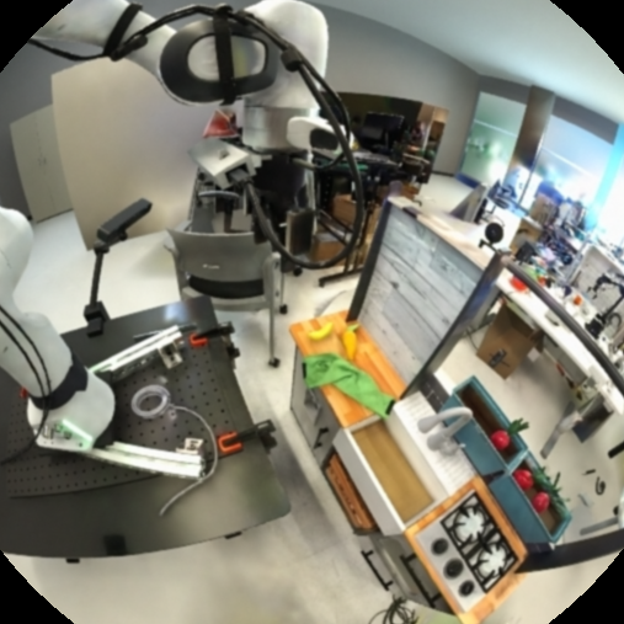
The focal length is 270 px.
### Depth-wise, which is further back, the red radish at (520, 476) or the green towel at (368, 396)?
The green towel, it's more distant.

### Please report the distance between the lens and the point at (159, 393). Use m.
Estimated at 0.48 metres.

### From the camera, how far is the point at (307, 318) (m)?
Roughly 1.75 metres.

### I need to know: is the point at (282, 401) nearer the camera than the grey tap nozzle at (432, 421) is?
No

### Need depth of the point at (453, 399) from the camera. Use m.
Depth: 0.59 metres.

